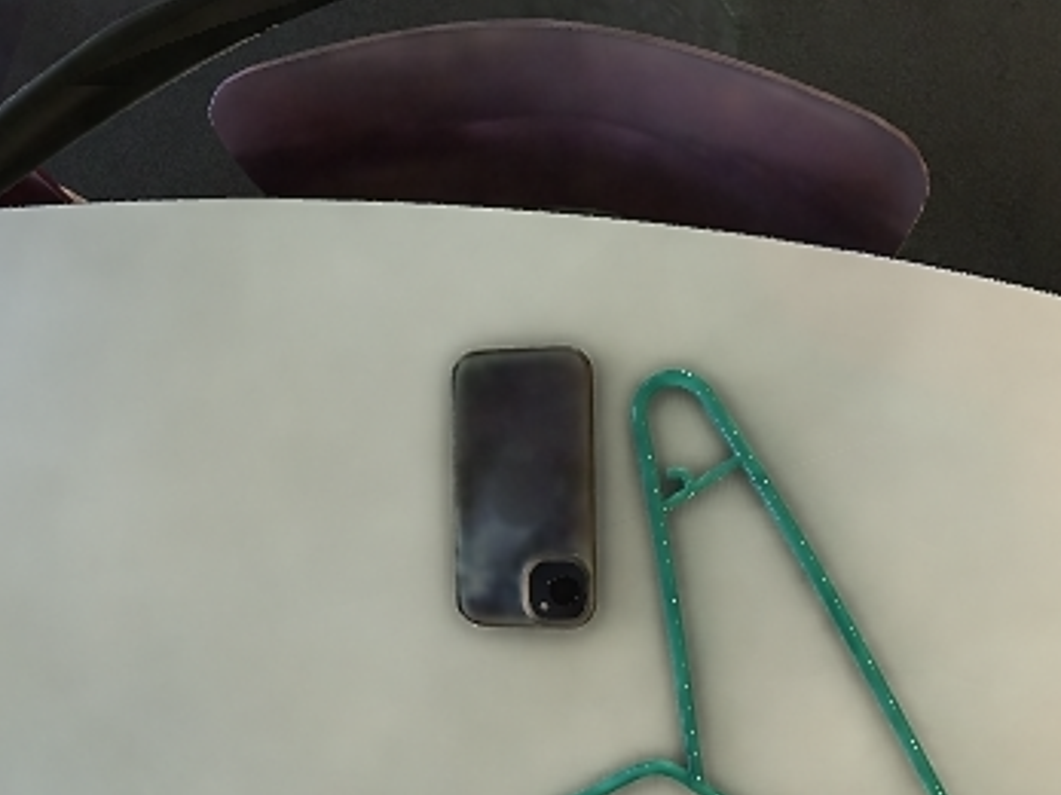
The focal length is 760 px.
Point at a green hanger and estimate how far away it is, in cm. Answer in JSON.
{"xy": [772, 496], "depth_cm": 38.4}
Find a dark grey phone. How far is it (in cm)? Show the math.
Pixel: (539, 527)
Edges: (524, 348), (524, 626)
Size in pixels = 626 - 348 = 278 px
Real size ≈ 15.2 cm
Depth = focal length · real size / size in pixels = 760 · 15.2 / 278 = 41.6 cm
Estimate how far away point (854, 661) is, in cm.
38.7
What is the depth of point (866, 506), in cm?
38.5
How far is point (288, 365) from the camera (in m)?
0.444
